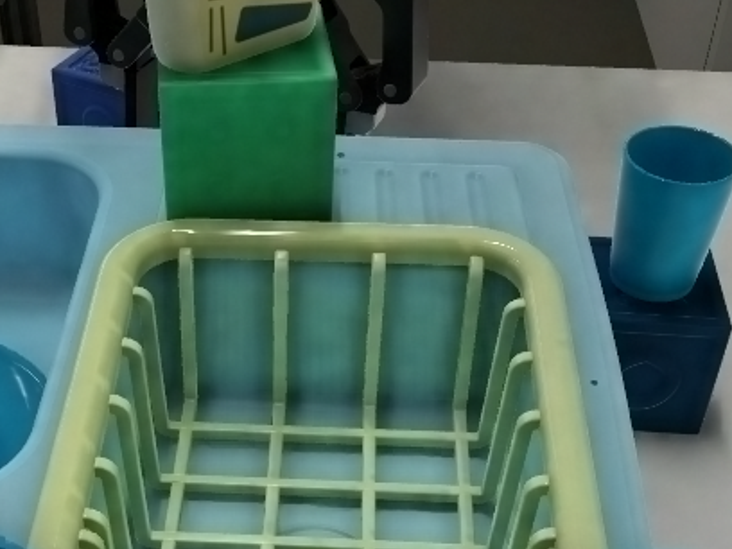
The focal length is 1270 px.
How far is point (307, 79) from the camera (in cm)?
38.1
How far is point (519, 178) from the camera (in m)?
0.442
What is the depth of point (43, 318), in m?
0.483
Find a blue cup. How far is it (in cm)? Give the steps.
Pixel: (670, 246)
Edges: (635, 297), (692, 127)
Size in pixels = sqrt((692 - 635)**2 + (297 - 127)**2) = 179 px
Real size ~ 6.3 cm
Distance from the camera = focal length * real size / size in pixels = 1270 * 6.3 / 179 = 44.7 cm
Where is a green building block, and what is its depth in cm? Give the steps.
Pixel: (252, 167)
Edges: (159, 112), (337, 112)
Size in pixels = 337 - 159 = 178 px
Real size ~ 5.4 cm
Distance from the camera = focal length * real size / size in pixels = 1270 * 5.4 / 178 = 38.5 cm
